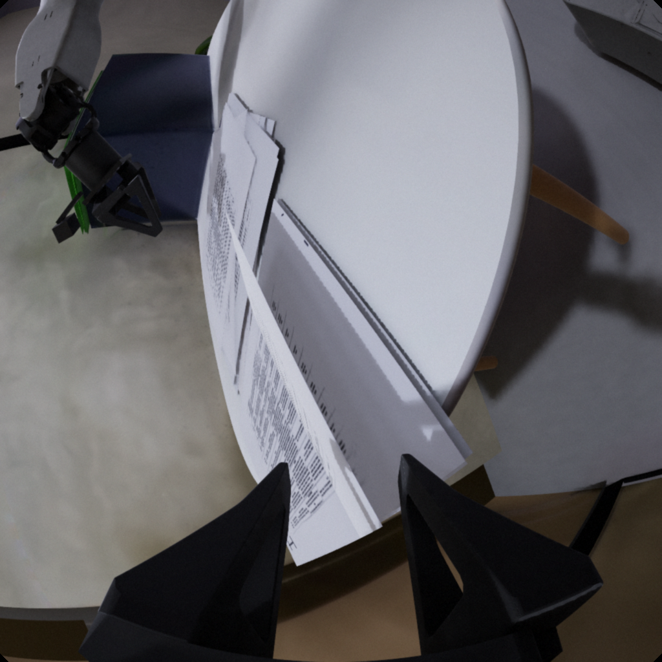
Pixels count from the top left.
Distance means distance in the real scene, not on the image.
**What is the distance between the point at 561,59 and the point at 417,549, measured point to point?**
1032 millimetres

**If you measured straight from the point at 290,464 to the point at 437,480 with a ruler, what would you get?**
209 millimetres

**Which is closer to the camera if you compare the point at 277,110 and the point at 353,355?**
the point at 353,355

